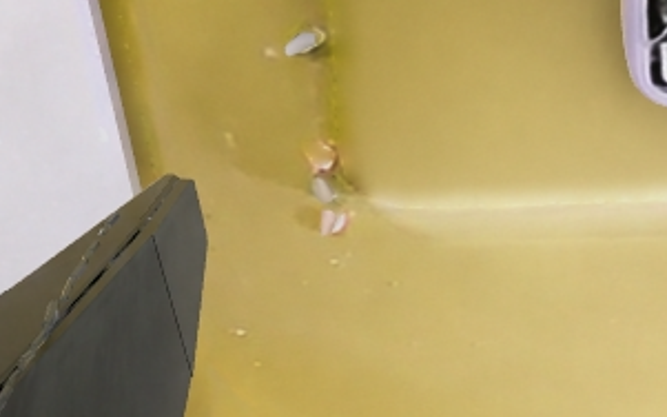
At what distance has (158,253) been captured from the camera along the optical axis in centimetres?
13.0

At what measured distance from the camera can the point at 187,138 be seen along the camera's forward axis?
387 mm

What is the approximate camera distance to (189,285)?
0.478 feet

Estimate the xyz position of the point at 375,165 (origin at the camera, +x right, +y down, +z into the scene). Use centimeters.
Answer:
(1.0, -1.1, 38.7)

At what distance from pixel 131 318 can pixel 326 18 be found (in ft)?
0.795

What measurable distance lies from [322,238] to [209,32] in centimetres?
6.8

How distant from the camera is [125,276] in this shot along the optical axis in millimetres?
121

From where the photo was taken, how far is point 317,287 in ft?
1.365

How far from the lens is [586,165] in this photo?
38.0cm

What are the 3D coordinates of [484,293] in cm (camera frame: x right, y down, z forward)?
(4.0, 2.3, 41.2)

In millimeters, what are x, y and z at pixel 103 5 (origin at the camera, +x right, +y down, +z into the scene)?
(-53, -47, 364)

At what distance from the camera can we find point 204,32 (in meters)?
0.366

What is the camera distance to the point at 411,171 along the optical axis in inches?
15.24

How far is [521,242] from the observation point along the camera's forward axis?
399 millimetres
